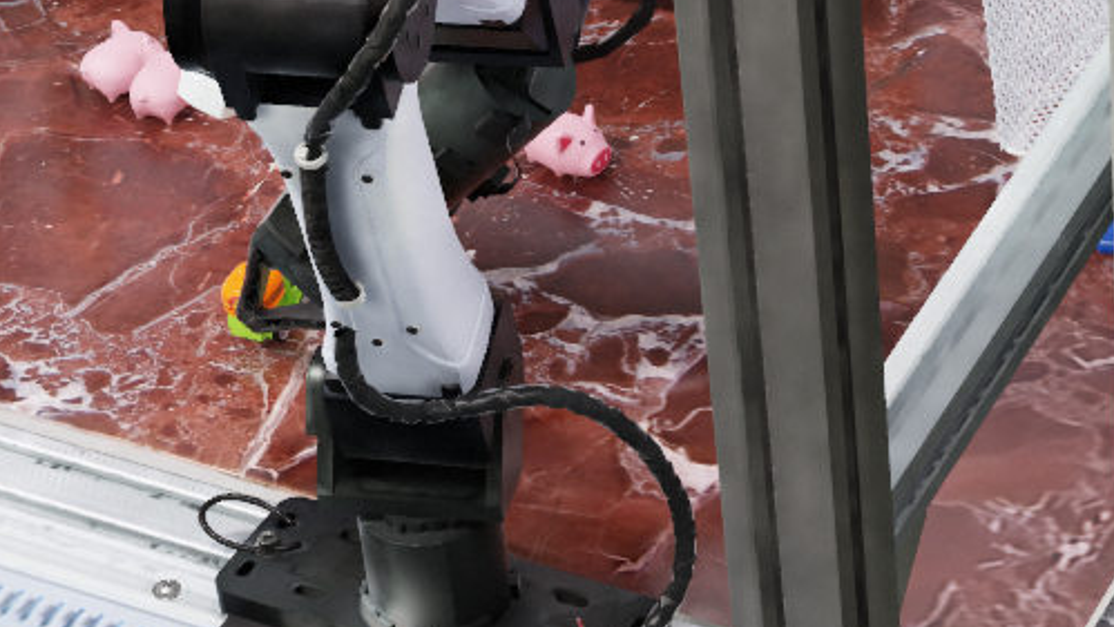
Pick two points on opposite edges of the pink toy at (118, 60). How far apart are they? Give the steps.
True size ≈ 3.8 cm
Endpoints: (97, 88), (140, 33)
Apparent size = √((140 − 97)² + (88 − 33)²) = 70 px
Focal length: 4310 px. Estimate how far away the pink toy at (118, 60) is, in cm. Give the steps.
Depth = focal length × true size / apparent size = 4310 × 3.8 / 70 = 234.0 cm
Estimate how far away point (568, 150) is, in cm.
215.8
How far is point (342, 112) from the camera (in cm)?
163.5
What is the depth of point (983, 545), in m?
1.93
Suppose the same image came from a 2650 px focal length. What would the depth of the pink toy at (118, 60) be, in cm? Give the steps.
Depth = focal length × true size / apparent size = 2650 × 3.8 / 70 = 143.9 cm
